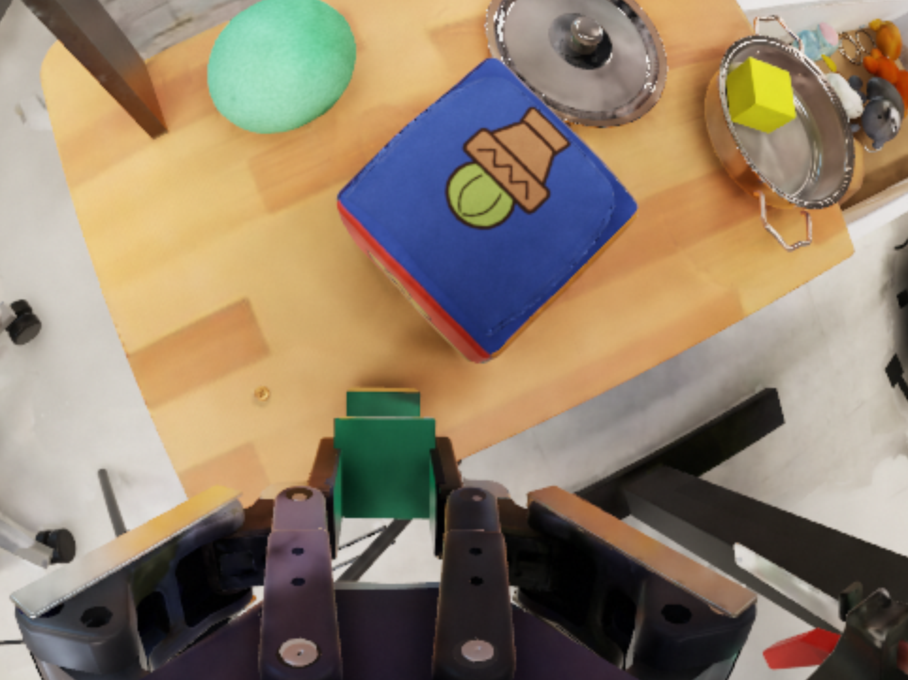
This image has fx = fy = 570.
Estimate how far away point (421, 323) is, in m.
0.251
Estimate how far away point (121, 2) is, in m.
0.198
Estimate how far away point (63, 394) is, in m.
0.819
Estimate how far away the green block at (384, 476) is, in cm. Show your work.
Physical size ~ 2.9 cm
Edge pixels: (384, 416), (384, 518)
Apparent size = 518 - 416 = 102 px
Distance = focal length * physical size / apparent size = 570 * 2.9 / 102 = 16.2 cm
